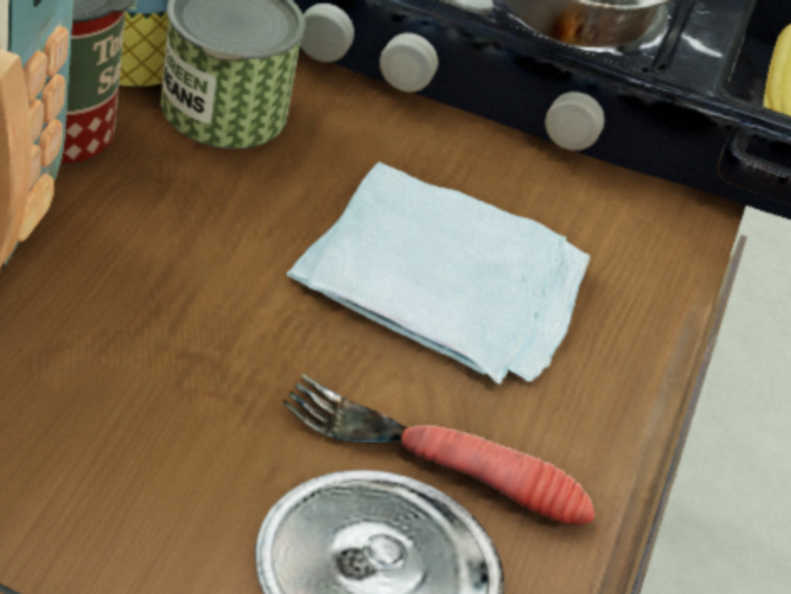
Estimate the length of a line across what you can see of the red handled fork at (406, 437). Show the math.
Actual size ≈ 13.1 cm
Opposite edges: (288, 394), (593, 506)
Apparent size = √((593 − 288)² + (506 − 394)²) = 325 px
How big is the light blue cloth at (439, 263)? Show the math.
Actual size ≈ 11.4 cm
Opposite edges: (342, 215), (568, 328)
Apparent size = √((568 − 342)² + (328 − 215)²) = 253 px
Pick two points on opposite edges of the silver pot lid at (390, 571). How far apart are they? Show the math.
Actual size ≈ 9.6 cm
Opposite edges: (256, 571), (502, 571)
Apparent size = 502 − 256 = 246 px
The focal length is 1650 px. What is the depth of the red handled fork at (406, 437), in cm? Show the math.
Distance = focal length × actual size ÷ apparent size = 1650 × 13.1 ÷ 325 = 66.5 cm
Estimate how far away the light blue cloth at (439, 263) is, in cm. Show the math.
Distance = focal length × actual size ÷ apparent size = 1650 × 11.4 ÷ 253 = 74.3 cm
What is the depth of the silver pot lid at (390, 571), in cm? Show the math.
Distance = focal length × actual size ÷ apparent size = 1650 × 9.6 ÷ 246 = 64.4 cm
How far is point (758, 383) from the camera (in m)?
1.83
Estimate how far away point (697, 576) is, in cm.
162.7
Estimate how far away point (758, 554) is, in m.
1.66
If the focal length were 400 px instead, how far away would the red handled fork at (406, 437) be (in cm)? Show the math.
Distance = focal length × actual size ÷ apparent size = 400 × 13.1 ÷ 325 = 16.1 cm
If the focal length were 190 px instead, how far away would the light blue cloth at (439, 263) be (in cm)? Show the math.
Distance = focal length × actual size ÷ apparent size = 190 × 11.4 ÷ 253 = 8.6 cm
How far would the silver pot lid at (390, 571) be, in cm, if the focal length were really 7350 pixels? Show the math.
Distance = focal length × actual size ÷ apparent size = 7350 × 9.6 ÷ 246 = 286.8 cm
